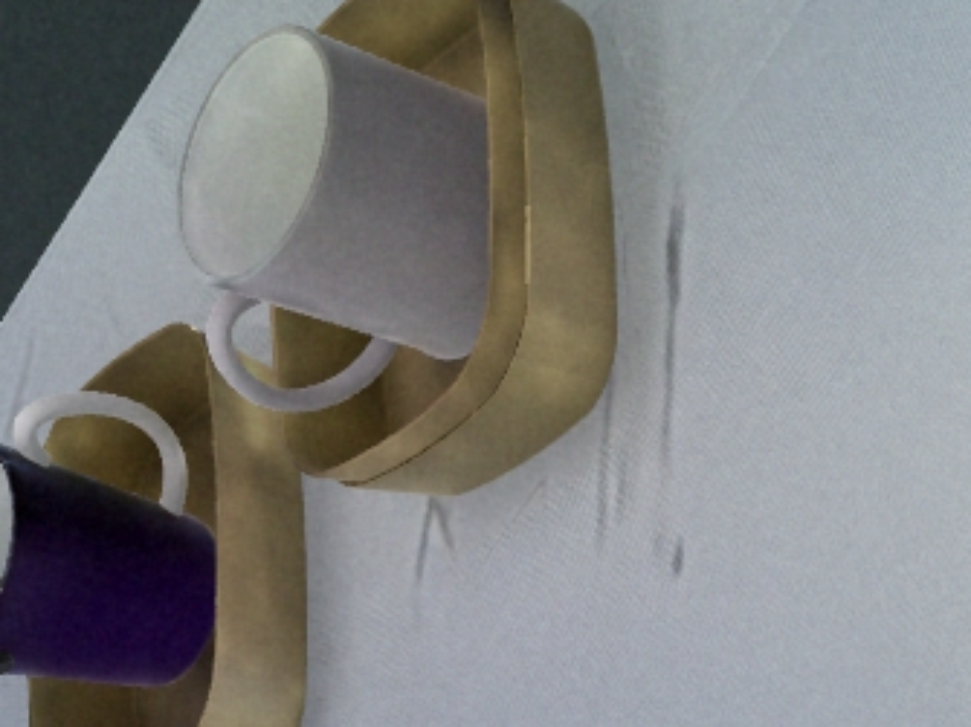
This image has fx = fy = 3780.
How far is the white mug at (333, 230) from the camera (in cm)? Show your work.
Actual size: about 12.2 cm
Opposite edges: (333, 37), (333, 405)
Size in pixels = 405 - 37 = 368 px
Depth = focal length * actual size / size in pixels = 3780 * 12.2 / 368 = 125.3 cm
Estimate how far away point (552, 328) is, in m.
1.16
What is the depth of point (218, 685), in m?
1.24
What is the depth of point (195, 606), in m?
1.29
